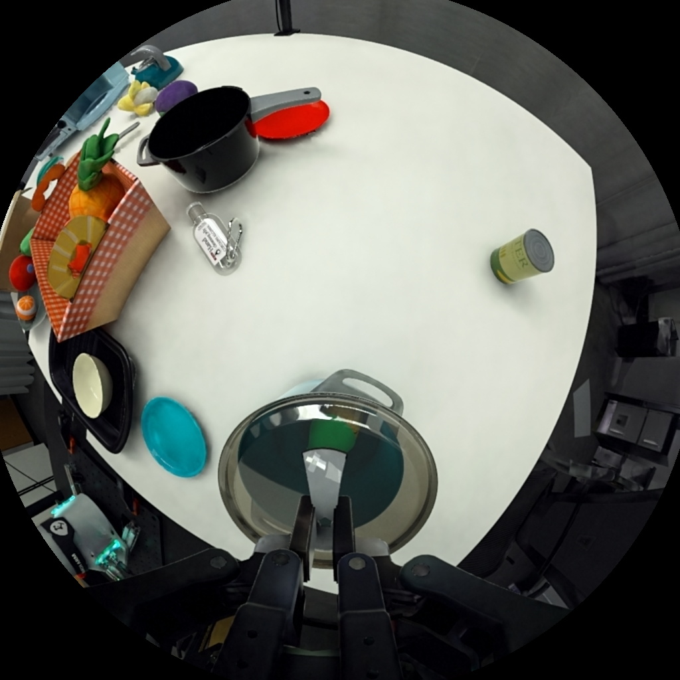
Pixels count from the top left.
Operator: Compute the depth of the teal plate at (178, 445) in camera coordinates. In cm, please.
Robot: About 22.3 centimetres
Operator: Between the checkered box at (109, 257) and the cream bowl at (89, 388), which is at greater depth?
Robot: The cream bowl
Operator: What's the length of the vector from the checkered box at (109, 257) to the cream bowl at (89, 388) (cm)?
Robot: About 19.7 centimetres
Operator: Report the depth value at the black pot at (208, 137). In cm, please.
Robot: About 21.2 centimetres
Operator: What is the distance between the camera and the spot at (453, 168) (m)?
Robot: About 0.225 metres
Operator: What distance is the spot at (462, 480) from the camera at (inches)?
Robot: About 8.9 inches
